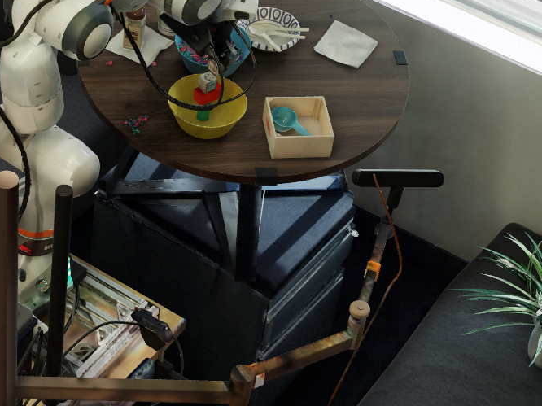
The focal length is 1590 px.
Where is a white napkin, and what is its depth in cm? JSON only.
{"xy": [350, 47], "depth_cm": 375.2}
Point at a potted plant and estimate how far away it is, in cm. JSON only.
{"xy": [536, 337], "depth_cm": 390.7}
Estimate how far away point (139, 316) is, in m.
3.206
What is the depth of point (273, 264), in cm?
384.0
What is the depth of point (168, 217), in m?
3.916
